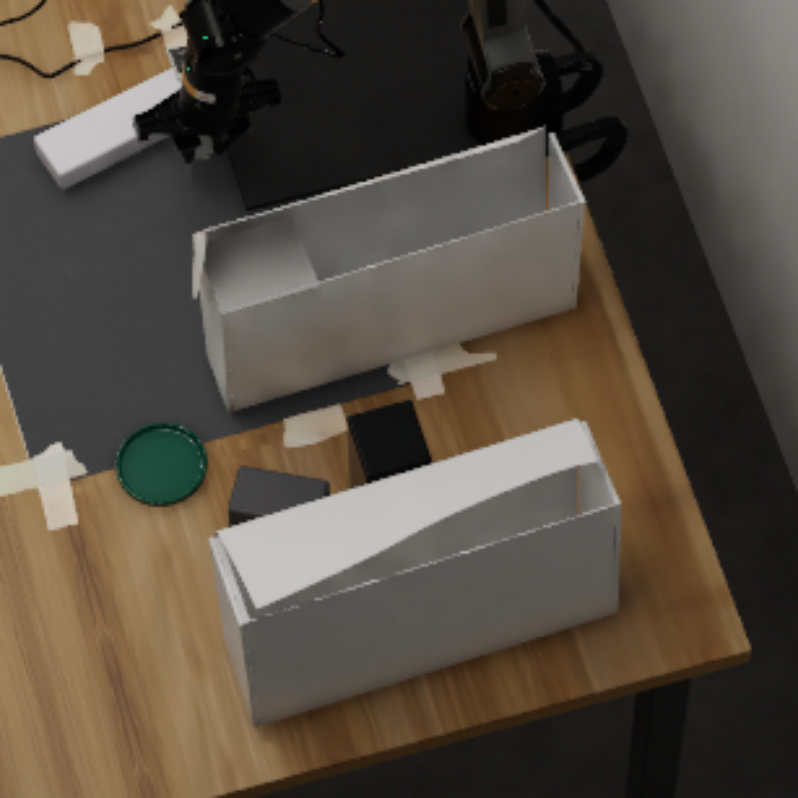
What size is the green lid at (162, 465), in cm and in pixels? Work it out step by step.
Actual size ≈ 8.7 cm
Edge pixels: (115, 465), (207, 465)
Size in the image = 207 - 115 = 92 px
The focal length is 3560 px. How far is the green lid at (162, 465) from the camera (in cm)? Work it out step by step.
Distance from the camera = focal length × actual size / size in the image = 3560 × 8.7 / 92 = 336.7 cm
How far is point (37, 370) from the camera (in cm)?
340.7
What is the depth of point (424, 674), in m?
3.25
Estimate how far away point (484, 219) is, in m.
3.41
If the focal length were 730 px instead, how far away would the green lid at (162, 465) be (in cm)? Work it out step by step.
Distance from the camera = focal length × actual size / size in the image = 730 × 8.7 / 92 = 69.0 cm
